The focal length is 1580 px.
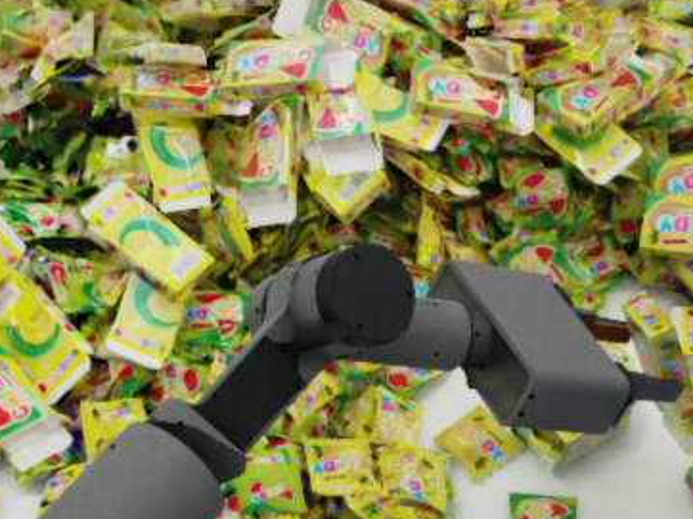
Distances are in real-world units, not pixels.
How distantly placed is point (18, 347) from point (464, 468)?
41.3 cm

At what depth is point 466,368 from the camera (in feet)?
3.39

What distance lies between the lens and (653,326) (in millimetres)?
1099

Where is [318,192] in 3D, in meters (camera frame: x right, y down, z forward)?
(-0.025, -0.061, 1.437)

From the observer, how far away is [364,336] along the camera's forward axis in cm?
89.2

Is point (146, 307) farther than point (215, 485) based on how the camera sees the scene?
Yes

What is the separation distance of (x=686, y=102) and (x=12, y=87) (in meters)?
0.67

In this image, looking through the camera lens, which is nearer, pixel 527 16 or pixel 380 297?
pixel 380 297

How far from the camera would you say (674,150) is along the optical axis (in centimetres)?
156.9

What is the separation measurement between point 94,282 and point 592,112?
1.607 ft

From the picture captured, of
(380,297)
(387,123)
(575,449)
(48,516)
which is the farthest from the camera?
(387,123)

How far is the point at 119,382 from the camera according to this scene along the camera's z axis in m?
1.41

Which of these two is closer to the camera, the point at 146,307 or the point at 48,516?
the point at 48,516

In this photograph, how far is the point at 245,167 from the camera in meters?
1.46

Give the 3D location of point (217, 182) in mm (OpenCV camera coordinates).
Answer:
(-122, -72, 1496)

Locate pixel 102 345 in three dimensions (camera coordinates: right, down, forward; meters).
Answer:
(-0.216, 0.076, 1.395)

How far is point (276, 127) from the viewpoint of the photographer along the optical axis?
4.802 ft

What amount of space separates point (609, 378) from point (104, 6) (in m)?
0.77

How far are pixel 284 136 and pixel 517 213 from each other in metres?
0.24

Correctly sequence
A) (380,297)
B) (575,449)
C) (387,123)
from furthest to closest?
(387,123) → (575,449) → (380,297)

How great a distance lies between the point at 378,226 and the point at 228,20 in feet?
0.84

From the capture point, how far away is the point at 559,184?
1526mm

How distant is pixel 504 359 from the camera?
3.350 ft
